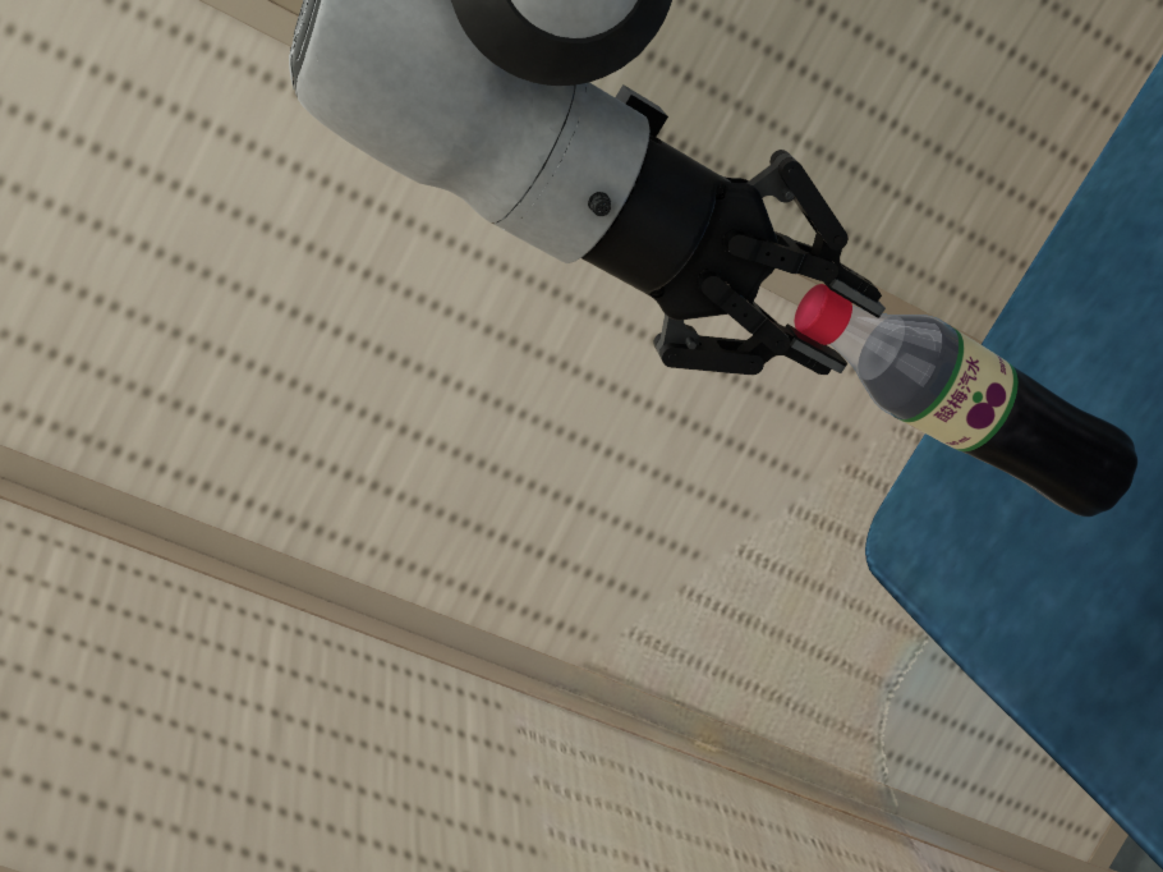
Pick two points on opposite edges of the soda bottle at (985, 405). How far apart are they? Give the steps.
True size ≈ 5.9 cm
Edge pixels: (959, 451), (1010, 363)
Size in pixels = √((1010 - 959)² + (451 - 363)²) = 102 px
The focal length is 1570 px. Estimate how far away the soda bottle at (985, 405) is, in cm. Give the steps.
Distance = focal length · true size / size in pixels = 1570 · 5.9 / 102 = 90.8 cm
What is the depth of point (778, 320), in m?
1.576
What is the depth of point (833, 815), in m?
1.717
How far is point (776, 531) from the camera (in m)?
1.642
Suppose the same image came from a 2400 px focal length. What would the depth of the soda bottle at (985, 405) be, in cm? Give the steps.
Distance = focal length · true size / size in pixels = 2400 · 5.9 / 102 = 138.8 cm
